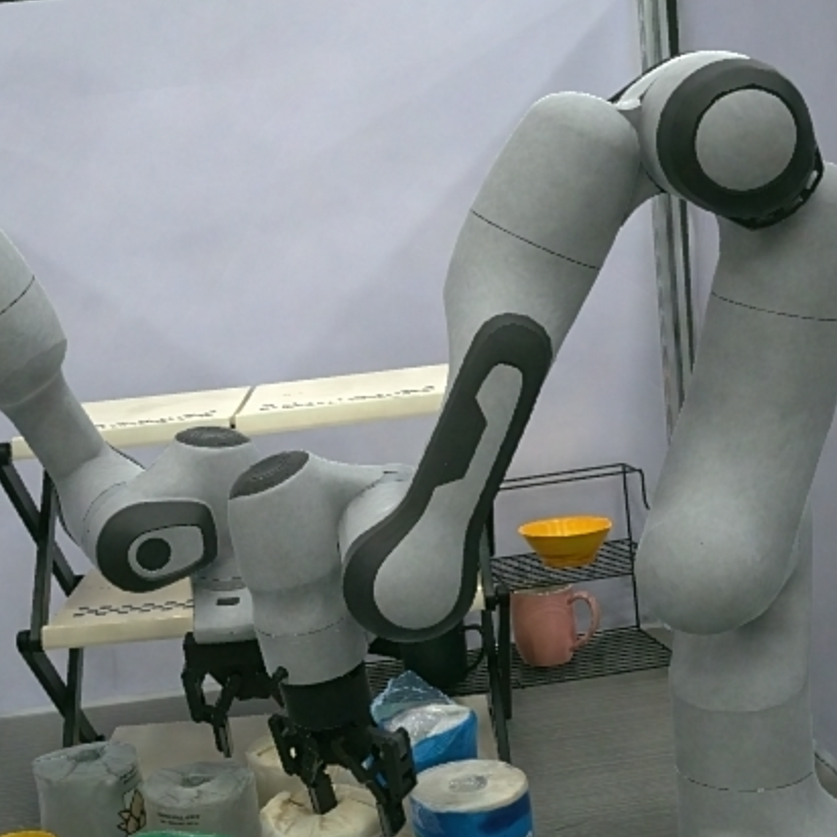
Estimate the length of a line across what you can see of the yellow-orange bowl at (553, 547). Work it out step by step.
Actual size: about 9.6 cm
Edges: (530, 546), (605, 538)
Size in the image = sqrt((605 - 530)^2 + (546 - 538)^2) = 75 px
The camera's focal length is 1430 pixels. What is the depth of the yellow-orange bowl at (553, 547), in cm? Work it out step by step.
Depth = focal length * actual size / size in the image = 1430 * 9.6 / 75 = 183.0 cm
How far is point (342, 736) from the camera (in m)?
1.20
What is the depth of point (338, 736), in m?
1.20
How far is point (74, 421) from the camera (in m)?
1.34
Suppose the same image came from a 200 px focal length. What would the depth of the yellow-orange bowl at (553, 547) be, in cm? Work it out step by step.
Depth = focal length * actual size / size in the image = 200 * 9.6 / 75 = 25.6 cm
